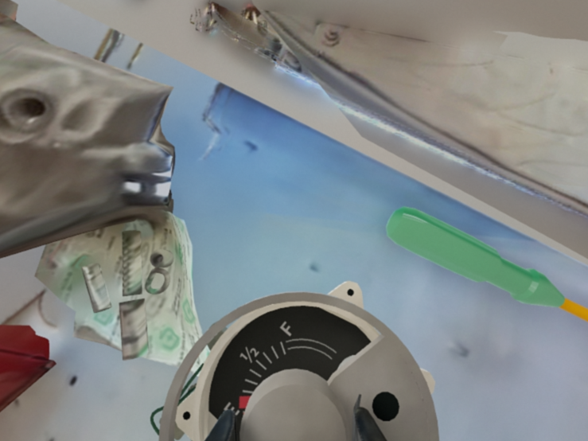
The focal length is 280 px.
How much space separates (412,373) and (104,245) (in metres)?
0.181

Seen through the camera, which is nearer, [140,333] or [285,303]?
[285,303]

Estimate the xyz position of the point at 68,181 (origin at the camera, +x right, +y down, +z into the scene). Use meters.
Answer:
(-0.102, -0.017, 0.129)

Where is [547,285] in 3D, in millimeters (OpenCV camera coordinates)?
(136, 35, 147)

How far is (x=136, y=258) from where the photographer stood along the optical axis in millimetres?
168

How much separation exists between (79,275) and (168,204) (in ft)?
0.227

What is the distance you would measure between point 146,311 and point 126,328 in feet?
0.045

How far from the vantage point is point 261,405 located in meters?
0.084

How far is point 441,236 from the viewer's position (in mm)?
153

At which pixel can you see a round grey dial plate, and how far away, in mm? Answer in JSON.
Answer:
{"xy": [301, 404], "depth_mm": 83}

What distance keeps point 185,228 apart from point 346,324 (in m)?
0.091

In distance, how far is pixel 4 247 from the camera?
4.69 inches

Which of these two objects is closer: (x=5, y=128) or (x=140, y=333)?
(x=5, y=128)

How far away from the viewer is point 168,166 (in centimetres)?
15.1

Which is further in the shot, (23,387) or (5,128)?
(23,387)

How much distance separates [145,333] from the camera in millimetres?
160

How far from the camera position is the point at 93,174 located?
134mm

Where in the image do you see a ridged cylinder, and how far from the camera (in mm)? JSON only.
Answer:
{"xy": [128, 284], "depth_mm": 163}

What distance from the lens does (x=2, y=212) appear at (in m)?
0.116

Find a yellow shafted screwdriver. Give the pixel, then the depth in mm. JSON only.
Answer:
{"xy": [472, 261], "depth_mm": 151}
